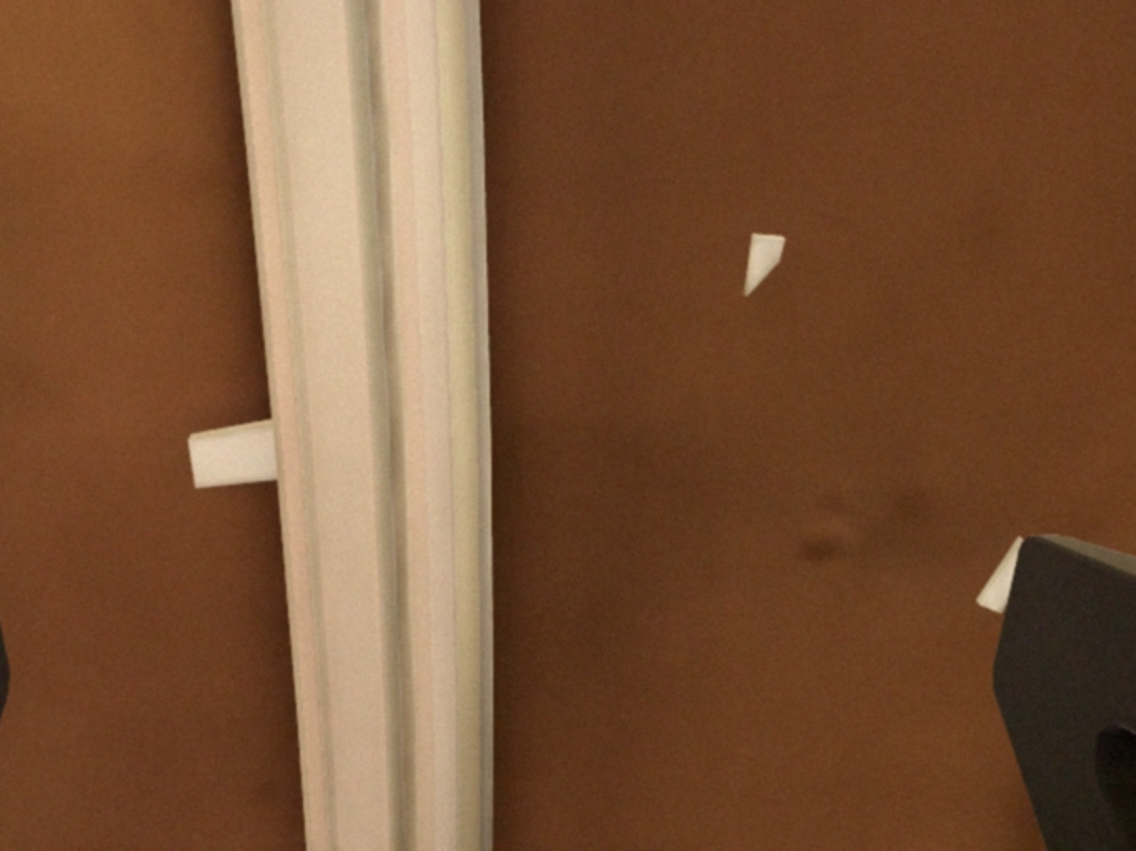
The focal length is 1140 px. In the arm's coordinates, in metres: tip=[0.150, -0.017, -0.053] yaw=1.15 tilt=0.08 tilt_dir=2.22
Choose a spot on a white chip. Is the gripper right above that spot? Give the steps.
White chip: at (215, 457)
Where the gripper would land: (485, 405)
Offset right in the picture ≈ -0.032 m
Offset up in the picture ≈ -0.009 m
Picture right, in the arm's axes = (cos(yaw), sin(yaw)) = (cos(1.15), sin(1.15)) = (0.408, 0.913)
Picture up, in the arm's axes = (-sin(yaw), cos(yaw)) = (-0.913, 0.408)
Move = offset right * picture right + offset up * picture up = -0.032 * (0.408, 0.913) + (-0.009) * (-0.913, 0.408) = (-0.005, -0.033) m
New position = tip + move = (0.150, -0.017) + (-0.005, -0.033) = (0.145, -0.050) m
Length of the move = sqrt((-0.005)^2 + (-0.033)^2) = 0.033 m
Lined up (within 0.02 m)? 0.033 >= 0.02, so no
